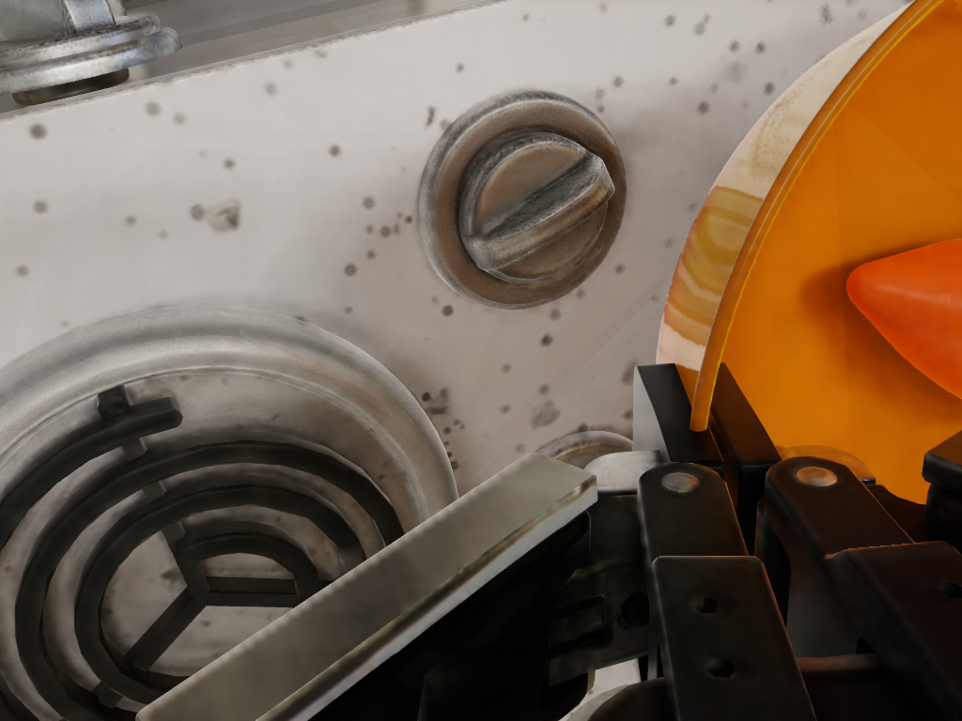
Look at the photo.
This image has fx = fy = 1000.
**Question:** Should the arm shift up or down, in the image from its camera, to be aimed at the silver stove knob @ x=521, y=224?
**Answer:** up

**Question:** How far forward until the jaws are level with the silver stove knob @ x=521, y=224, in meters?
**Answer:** around 0.067 meters

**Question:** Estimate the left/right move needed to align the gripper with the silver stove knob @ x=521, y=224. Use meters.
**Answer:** left 0.024 meters

